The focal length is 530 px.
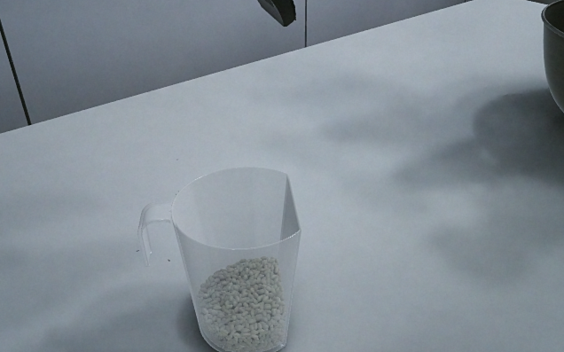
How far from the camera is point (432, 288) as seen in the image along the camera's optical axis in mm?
325

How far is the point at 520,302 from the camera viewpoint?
1.033 feet

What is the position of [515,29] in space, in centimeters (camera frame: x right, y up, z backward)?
(33.2, 20.8, -75.5)

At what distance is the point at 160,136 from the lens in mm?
493

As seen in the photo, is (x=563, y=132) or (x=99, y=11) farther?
(x=99, y=11)

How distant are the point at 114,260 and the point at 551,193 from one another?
32.6 centimetres

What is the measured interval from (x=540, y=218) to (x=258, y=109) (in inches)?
11.05

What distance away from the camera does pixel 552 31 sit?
452 mm

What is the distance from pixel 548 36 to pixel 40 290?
448mm

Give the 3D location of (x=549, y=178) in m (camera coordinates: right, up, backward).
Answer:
(0.215, -0.002, -0.428)

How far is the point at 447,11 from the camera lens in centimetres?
83.8

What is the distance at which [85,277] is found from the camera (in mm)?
337

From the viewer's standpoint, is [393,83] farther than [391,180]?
Yes

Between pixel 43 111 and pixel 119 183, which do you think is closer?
pixel 119 183

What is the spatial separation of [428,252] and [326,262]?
0.069m

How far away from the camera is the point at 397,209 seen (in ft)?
1.294

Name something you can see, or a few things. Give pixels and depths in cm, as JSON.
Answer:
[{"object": "translucent plastic measuring cup", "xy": [246, 231], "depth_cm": 31.3}]

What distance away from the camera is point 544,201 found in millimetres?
401
